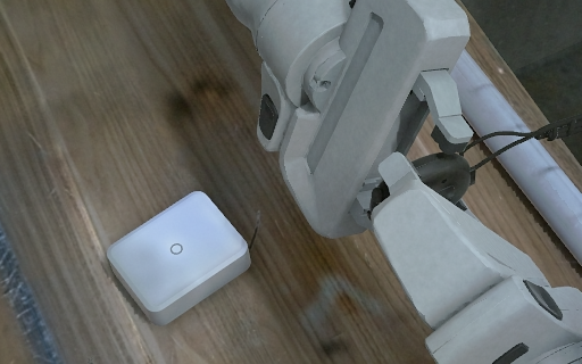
[request] Distance of the point at column 397, row 213 from the lens? In m, please.
[reply] 0.718
[request] Given the white box @ column 184, row 246 and the point at column 344, row 81, return the one farther from the camera.
[reply] white box @ column 184, row 246
[request] Looking at this photo, would you say the point at column 530, row 315 is nearer to the camera than the point at column 323, row 334? Answer yes or no.
[reply] yes
[request] depth from camera for the point at column 333, row 34
In m, please.
[reply] 0.858
[request] Can you see whether the point at column 463, row 345 or the point at column 133, row 155 is farther from the camera?
[reply] point at column 133, row 155
